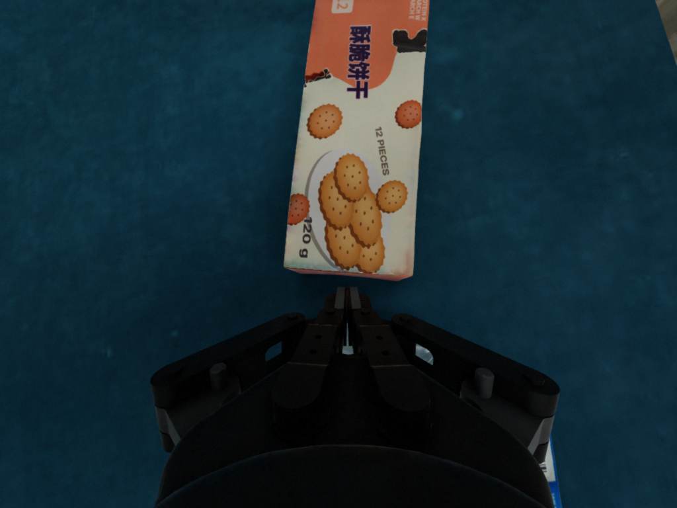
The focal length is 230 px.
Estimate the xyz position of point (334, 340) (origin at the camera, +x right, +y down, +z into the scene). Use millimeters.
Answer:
(-1, 32, 83)

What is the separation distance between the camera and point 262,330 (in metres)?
0.098

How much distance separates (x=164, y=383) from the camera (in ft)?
0.224

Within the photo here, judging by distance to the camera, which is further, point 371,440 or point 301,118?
point 301,118

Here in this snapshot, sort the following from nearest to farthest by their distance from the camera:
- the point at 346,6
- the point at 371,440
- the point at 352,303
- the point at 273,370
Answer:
the point at 371,440, the point at 273,370, the point at 352,303, the point at 346,6

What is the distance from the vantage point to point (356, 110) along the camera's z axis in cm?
16.4

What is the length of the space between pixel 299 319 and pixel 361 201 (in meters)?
0.089

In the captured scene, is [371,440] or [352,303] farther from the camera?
[352,303]

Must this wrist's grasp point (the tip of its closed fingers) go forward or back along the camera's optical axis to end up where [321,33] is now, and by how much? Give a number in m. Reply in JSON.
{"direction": "forward", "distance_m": 0.021}

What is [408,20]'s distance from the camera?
172 mm

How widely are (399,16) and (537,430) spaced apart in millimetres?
253

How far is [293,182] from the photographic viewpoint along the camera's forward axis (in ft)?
0.522

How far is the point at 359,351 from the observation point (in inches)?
3.57

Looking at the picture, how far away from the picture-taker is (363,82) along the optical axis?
0.167m

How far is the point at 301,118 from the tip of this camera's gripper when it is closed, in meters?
0.137

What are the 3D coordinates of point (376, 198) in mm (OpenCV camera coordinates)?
(26, -38, 156)

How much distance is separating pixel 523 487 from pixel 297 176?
0.542 feet

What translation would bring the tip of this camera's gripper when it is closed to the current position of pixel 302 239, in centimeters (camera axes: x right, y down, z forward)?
(-3.0, -4.4, 0.1)

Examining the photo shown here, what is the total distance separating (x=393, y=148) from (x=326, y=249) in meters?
0.085

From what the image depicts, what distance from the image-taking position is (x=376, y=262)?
5.91 inches

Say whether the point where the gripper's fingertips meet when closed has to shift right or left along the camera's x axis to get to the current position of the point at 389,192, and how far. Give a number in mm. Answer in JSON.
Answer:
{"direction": "right", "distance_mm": 29}

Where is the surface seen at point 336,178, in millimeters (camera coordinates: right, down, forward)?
(-2, -52, 158)

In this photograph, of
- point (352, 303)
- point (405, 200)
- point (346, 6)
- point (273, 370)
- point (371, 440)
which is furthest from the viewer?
point (346, 6)

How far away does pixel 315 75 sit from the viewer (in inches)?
6.72

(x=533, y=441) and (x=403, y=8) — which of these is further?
(x=403, y=8)

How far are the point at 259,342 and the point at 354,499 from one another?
0.077 m

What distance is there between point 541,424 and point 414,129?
16.6 centimetres
